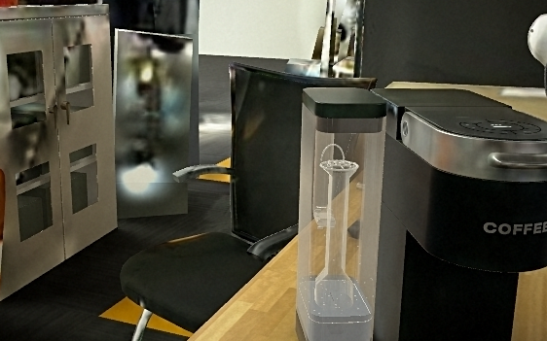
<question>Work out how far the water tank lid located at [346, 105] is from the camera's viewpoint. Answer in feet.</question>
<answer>2.3 ft</answer>
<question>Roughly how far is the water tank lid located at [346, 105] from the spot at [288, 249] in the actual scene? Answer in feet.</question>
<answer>1.6 ft</answer>
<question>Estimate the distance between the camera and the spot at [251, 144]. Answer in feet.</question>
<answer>6.6 ft</answer>
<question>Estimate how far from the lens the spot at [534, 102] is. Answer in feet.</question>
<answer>6.9 ft</answer>
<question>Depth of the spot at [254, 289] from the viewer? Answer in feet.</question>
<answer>3.3 ft</answer>
